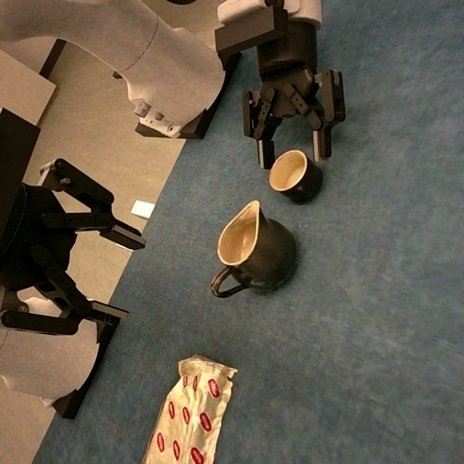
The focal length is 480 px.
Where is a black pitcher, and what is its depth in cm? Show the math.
Pixel: (266, 244)
Opposite edges: (213, 295), (283, 225)
Size in pixels = sqrt((283 - 213)**2 + (295 - 225)**2) = 99 px
Real size ~ 11.6 cm
Depth = focal length * real size / size in pixels = 480 * 11.6 / 99 = 56.2 cm
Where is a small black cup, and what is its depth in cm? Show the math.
Pixel: (298, 188)
Opposite edges: (276, 160), (316, 193)
Size in pixels = sqrt((316 - 276)**2 + (193 - 160)**2) = 52 px
Real size ~ 6.7 cm
Depth = focal length * real size / size in pixels = 480 * 6.7 / 52 = 61.8 cm
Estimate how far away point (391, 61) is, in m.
0.603
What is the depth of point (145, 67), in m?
0.751
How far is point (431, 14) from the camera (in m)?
0.589
